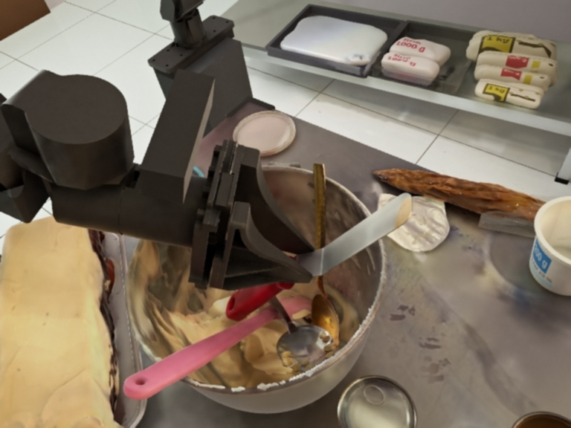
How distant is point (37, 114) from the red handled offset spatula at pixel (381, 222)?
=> Best guess: 24.0cm.
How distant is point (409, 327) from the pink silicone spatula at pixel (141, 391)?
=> Best guess: 34.0cm.
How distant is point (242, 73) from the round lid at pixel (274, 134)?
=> Best guess: 32.3cm.
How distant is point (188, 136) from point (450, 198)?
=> Best guess: 44.7cm.
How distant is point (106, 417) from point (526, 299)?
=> Best guess: 48.0cm.
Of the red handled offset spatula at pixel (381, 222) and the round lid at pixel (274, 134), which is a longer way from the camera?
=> The round lid lies farther out.
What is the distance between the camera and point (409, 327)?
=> About 53.9cm from the camera.
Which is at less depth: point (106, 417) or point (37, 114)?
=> Should be point (37, 114).
